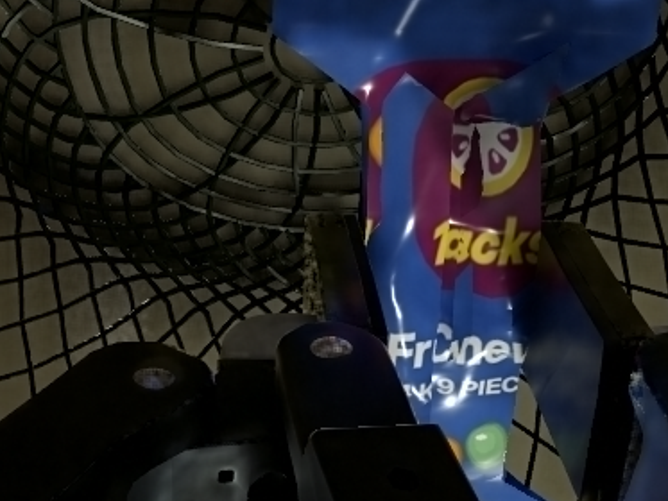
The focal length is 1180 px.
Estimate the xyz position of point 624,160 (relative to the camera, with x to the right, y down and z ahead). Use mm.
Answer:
(66, -21, 273)

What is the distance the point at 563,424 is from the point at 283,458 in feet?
0.15

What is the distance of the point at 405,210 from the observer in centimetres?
15.6

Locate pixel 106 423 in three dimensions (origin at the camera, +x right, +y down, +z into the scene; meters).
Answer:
(-0.021, 0.016, 0.106)

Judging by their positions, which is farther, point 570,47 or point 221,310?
point 221,310

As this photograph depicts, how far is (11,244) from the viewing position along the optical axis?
0.877ft

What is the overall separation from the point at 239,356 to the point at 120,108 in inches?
5.40

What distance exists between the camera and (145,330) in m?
0.28

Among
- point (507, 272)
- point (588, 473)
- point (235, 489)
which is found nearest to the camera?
point (235, 489)

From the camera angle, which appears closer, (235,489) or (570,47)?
(235,489)

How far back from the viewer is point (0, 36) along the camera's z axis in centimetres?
24.6

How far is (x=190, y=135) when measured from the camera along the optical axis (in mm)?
261

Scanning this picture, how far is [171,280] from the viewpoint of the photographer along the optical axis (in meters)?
0.28

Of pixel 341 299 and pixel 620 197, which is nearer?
pixel 341 299

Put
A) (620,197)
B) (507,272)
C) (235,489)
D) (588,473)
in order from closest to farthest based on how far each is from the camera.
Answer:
(235,489) → (588,473) → (507,272) → (620,197)

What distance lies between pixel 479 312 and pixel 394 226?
0.02 metres

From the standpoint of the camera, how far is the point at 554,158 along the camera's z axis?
0.884ft

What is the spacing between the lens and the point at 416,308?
0.16 m

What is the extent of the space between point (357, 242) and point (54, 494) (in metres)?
0.07

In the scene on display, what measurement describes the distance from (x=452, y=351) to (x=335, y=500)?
7.6cm

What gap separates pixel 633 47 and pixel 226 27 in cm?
11.6

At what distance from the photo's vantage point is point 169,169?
264mm

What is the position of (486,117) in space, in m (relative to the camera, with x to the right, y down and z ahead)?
(0.021, -0.018, 0.161)
